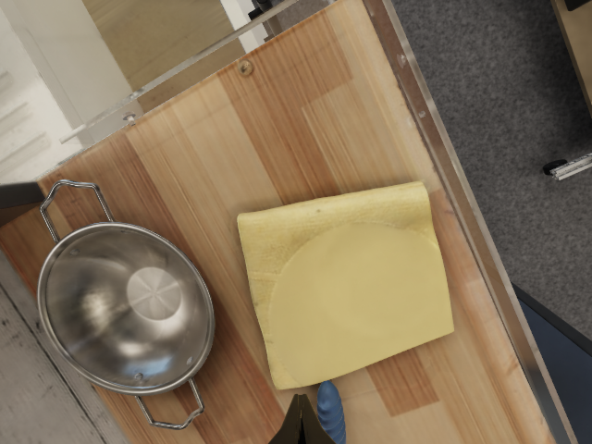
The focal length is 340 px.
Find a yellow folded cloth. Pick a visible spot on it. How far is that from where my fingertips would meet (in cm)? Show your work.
Where the fingertips would meet: pixel (301, 407), depth ≈ 14.9 cm
Yellow folded cloth: pixel (387, 265), depth ≈ 17.8 cm
Ahead = object depth − fingertip depth = 17.8 − 14.9 = 2.9 cm
Right of the fingertips ≈ 4.6 cm
Down from the fingertips ≈ -5.9 cm
Total distance = √(ahead² + right² + down²) = √(2.9² + 4.6² + (-5.9)²) = 8.0 cm
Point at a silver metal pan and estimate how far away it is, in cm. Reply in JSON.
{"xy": [145, 345], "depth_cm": 20.3}
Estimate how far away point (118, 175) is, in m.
0.19
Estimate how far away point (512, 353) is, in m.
0.19
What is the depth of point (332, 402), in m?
0.19
